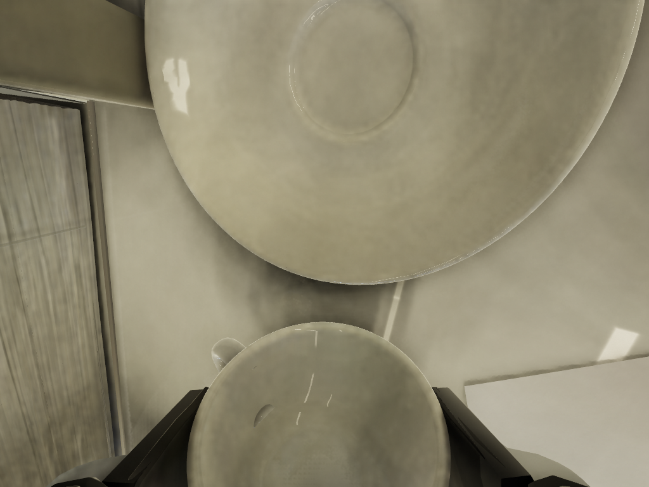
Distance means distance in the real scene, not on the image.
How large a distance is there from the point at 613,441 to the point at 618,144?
0.314 ft

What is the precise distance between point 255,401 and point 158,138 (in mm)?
107

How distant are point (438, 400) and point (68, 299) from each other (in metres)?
0.16

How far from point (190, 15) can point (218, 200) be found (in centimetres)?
5.4

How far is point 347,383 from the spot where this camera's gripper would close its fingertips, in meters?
0.02

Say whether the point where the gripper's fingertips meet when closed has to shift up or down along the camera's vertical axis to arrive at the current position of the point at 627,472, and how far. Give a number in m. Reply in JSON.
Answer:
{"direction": "down", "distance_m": 0.023}

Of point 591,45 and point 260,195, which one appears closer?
point 591,45

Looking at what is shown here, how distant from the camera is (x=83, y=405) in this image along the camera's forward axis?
0.545 feet

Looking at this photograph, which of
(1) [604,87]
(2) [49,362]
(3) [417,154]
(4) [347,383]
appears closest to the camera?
(1) [604,87]

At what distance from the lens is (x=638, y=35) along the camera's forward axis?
0.240 feet

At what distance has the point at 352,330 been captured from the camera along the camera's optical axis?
101 millimetres

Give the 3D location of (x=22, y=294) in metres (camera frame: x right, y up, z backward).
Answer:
(-0.124, -0.021, -0.125)

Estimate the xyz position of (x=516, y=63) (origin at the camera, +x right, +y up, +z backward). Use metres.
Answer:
(0.046, 0.043, -0.073)

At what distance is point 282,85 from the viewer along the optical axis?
9.3 cm

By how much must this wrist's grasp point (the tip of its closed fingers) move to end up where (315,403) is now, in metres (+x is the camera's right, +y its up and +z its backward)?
(-0.003, -0.008, -0.021)

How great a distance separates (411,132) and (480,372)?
87 mm

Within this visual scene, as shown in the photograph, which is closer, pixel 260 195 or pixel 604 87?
pixel 604 87

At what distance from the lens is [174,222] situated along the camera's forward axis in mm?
133

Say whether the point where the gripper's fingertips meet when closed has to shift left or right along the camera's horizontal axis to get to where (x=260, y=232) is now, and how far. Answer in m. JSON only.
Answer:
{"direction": "left", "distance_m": 0.020}

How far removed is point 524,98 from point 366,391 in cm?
9.9

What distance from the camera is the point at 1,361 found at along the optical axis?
4.88 inches

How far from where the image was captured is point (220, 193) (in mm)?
100

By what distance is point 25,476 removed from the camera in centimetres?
14.5

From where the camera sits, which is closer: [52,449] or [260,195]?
[260,195]

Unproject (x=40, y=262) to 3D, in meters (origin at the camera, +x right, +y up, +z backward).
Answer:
(-0.119, -0.008, -0.128)

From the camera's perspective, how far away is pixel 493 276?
0.325 feet

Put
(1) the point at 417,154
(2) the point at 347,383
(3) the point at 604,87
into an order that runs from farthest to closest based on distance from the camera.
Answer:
(2) the point at 347,383, (1) the point at 417,154, (3) the point at 604,87
